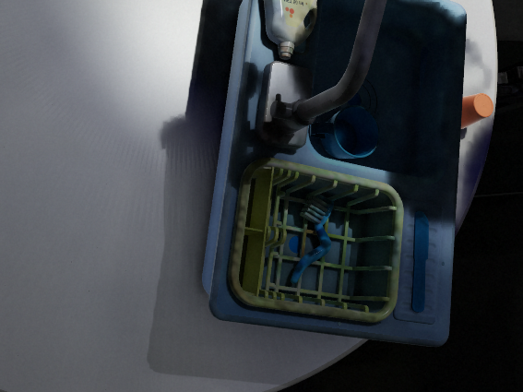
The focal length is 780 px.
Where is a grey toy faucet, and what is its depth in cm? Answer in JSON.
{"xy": [285, 88], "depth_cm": 77.3}
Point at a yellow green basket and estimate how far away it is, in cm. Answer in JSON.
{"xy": [244, 261], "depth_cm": 77.3}
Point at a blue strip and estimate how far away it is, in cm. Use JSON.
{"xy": [419, 259], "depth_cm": 81.2}
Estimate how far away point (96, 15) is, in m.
0.820
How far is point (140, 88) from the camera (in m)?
0.825
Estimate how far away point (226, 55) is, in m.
0.878
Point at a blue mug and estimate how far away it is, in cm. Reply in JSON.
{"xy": [356, 141], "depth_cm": 88.2}
